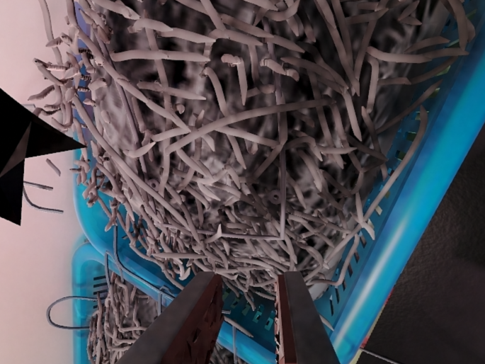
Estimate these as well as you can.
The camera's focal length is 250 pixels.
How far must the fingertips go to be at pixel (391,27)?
Around 0.105 meters, I'd say.
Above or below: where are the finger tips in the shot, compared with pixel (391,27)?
The finger tips appear below pixel (391,27) in the shot.
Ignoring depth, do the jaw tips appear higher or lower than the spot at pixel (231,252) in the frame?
The jaw tips are lower in the frame.
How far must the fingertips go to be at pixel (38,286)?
Around 0.217 meters, I'd say.
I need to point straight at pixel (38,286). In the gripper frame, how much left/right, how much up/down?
It's 0.178 meters to the left and 0.044 meters down in the gripper's frame.
